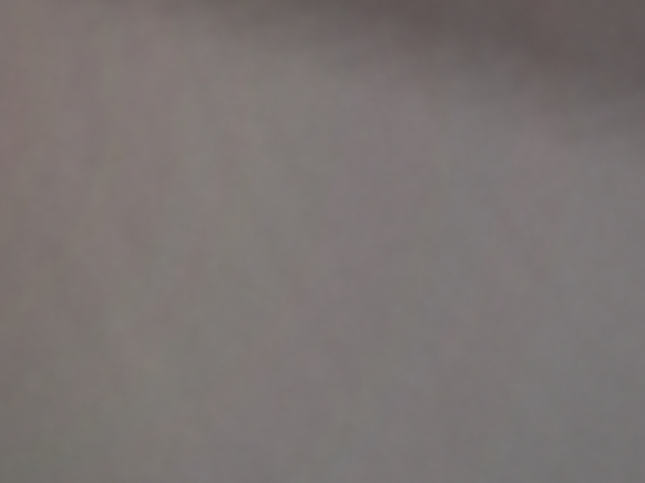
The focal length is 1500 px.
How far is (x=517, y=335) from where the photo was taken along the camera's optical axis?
95.6 cm

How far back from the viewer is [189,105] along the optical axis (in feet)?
3.25

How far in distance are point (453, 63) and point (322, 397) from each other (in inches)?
9.21

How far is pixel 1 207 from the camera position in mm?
991

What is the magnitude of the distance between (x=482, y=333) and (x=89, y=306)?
0.840 ft

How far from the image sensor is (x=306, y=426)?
0.96 metres

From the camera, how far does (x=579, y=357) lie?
951 mm

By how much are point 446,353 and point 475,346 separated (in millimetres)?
19

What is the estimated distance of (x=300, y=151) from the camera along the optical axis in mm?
980

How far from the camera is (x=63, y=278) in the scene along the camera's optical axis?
0.98 metres

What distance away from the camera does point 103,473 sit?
0.96 metres

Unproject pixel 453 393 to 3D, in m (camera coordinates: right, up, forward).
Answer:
(0.084, -0.097, 0.954)

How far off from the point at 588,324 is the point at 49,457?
1.175ft

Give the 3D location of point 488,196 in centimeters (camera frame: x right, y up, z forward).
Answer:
(10.7, 2.9, 96.8)

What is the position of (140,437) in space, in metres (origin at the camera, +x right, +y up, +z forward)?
(-0.118, -0.127, 0.965)

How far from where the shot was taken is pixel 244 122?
98.5 centimetres

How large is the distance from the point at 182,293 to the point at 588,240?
10.41 inches

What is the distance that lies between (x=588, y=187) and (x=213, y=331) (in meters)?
0.26
